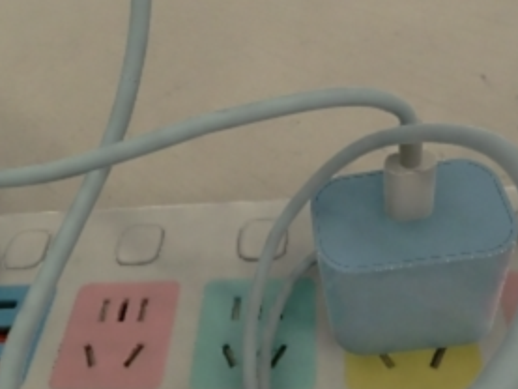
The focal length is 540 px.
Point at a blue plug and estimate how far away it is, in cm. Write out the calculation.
Position in the image: (389, 238)
Endpoints: (318, 259), (517, 234)
Size in pixels = √((517 - 318)² + (259 - 234)²) = 201 px
True size ≈ 4.1 cm
Distance = focal length · true size / size in pixels = 540 · 4.1 / 201 = 11.0 cm
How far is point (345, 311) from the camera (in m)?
0.126
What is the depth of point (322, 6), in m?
0.311
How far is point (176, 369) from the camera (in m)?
0.151
